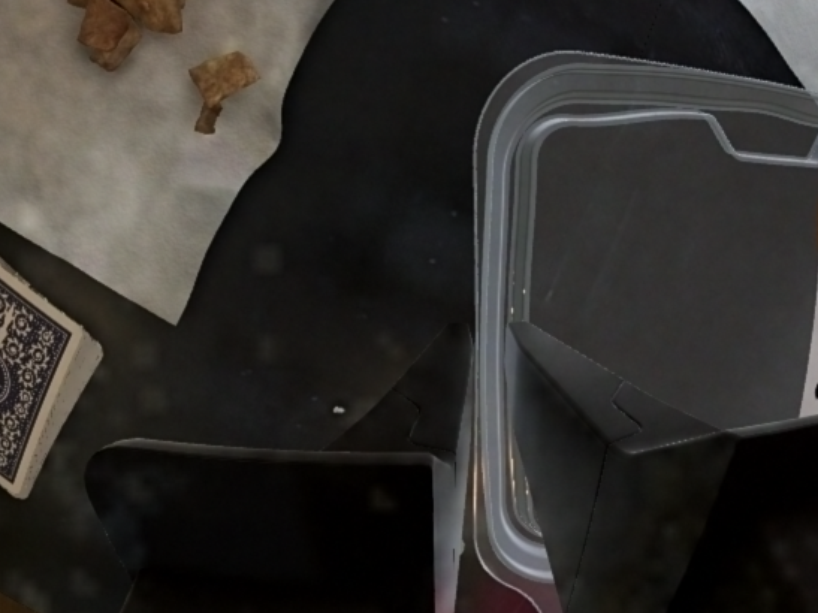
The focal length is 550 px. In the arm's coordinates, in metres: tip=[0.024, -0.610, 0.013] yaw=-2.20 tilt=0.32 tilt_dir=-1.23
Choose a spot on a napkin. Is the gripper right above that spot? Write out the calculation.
Napkin: pixel (112, 135)
Going straight down, the gripper lands at: (411, 284)
Error right in the picture ≈ -0.108 m
Error up in the picture ≈ 0.057 m
Picture right, in the arm's axes = (cos(yaw), sin(yaw)) = (cos(-2.20), sin(-2.20)) = (-0.589, -0.808)
Picture up, in the arm's axes = (-sin(yaw), cos(yaw)) = (0.808, -0.589)
Move = error right × picture right + error up × picture up = -0.108 × (-0.589, -0.808) + 0.057 × (0.808, -0.589) = (0.110, 0.054) m
Target = tip + move = (0.024, -0.610) + (0.110, 0.054) = (0.134, -0.556) m
Distance to move = √(0.110² + 0.054²) = 0.123 m
Lined up (within 0.02 m)? 0.123 ≥ 0.02, so no
